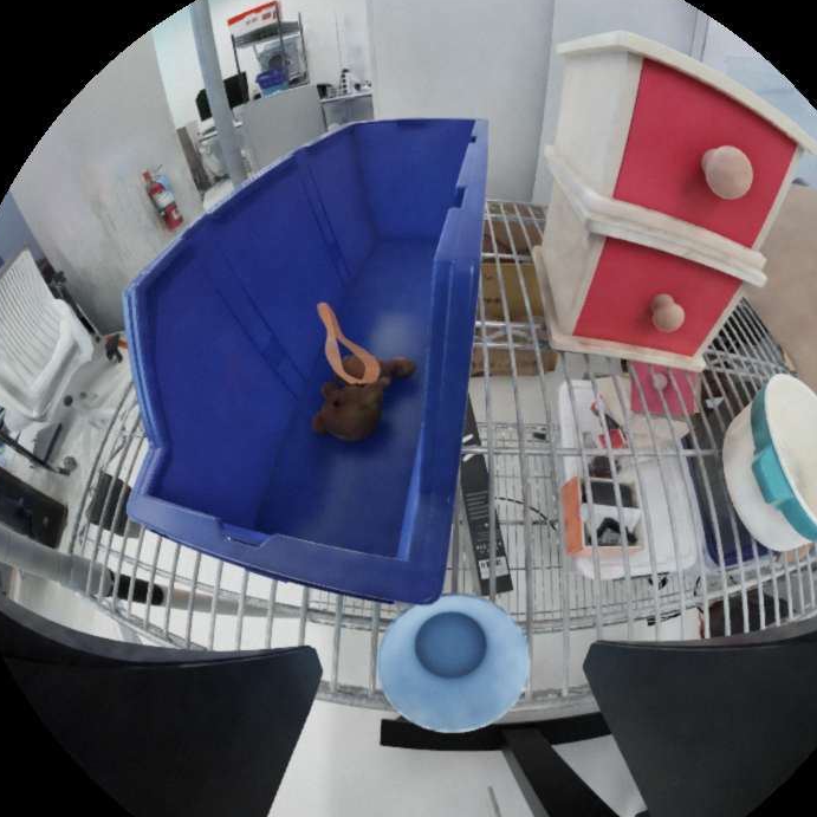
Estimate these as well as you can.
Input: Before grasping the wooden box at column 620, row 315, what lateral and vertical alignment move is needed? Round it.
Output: 0.13 metres to the right, 0.11 metres up
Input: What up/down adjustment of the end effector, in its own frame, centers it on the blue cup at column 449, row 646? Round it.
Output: 0.06 metres down
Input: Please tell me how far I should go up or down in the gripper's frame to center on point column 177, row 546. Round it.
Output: 0.03 metres down
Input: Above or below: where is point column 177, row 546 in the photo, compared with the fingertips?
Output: Above
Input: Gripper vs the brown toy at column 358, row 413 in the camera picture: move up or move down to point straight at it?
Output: Up
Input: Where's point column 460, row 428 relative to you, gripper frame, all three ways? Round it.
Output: 0.00 metres to the right, 0.06 metres up, 0.03 metres forward
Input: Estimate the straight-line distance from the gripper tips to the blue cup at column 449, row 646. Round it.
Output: Roughly 0.08 metres
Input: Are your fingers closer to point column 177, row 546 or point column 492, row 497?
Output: Point column 492, row 497
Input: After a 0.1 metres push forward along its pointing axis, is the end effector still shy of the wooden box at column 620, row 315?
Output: Yes
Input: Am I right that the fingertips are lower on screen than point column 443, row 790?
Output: No
